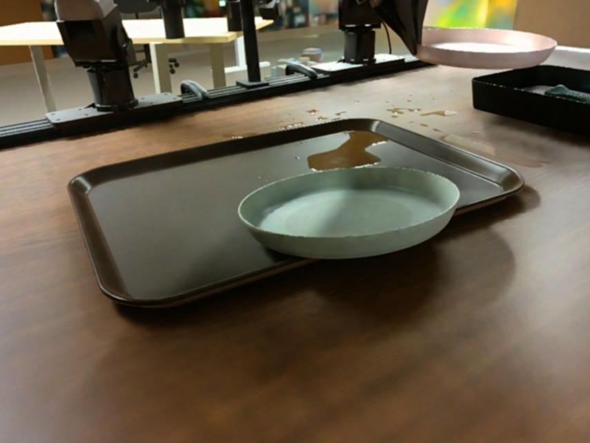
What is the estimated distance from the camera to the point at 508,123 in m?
0.709

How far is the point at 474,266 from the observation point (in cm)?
38.8

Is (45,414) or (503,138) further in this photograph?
(503,138)

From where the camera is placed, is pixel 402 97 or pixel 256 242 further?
pixel 402 97

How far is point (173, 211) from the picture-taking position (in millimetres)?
490

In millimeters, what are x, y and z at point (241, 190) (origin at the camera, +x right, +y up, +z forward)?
(-56, 32, 528)

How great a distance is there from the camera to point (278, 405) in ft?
0.898

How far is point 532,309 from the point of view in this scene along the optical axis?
338mm

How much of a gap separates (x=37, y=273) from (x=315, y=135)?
39.4 cm

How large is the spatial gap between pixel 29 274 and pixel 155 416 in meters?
0.202

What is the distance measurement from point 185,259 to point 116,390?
13.8cm

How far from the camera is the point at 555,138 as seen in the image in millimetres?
646

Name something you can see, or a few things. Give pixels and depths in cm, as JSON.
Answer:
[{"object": "pale green plate", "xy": [338, 208], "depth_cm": 46.1}, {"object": "pale pink plate", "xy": [491, 45], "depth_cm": 71.2}]

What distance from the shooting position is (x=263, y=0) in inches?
76.83

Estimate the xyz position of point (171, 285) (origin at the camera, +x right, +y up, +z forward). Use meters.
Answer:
(-0.093, -0.048, 0.376)

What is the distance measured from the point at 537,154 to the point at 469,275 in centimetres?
29.4

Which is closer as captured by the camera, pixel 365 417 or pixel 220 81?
pixel 365 417

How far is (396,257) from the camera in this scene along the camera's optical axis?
404 millimetres
